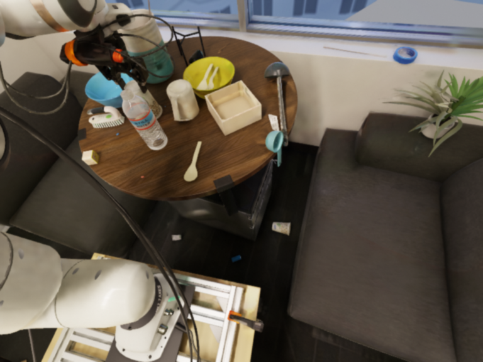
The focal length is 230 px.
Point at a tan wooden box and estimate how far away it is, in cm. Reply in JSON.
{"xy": [223, 107], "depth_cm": 76.9}
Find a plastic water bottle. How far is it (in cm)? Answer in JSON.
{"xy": [155, 131], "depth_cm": 64.6}
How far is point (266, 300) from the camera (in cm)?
138.7
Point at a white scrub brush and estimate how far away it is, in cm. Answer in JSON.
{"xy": [112, 117], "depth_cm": 76.2}
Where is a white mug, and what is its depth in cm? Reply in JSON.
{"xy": [185, 93], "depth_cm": 68.4}
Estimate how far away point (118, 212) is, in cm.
141.8
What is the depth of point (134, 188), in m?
0.652
